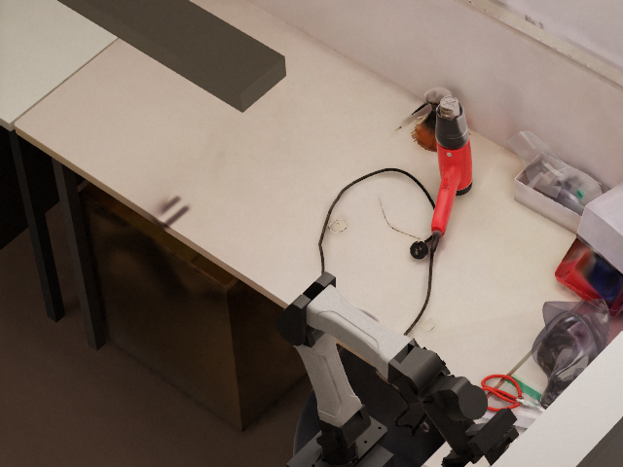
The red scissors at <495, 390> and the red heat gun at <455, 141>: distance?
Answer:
0.52 m
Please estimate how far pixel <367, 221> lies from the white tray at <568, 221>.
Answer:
0.40 m
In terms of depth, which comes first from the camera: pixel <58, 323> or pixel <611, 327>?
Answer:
pixel <611, 327>
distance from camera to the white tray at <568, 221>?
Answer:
4.51 m
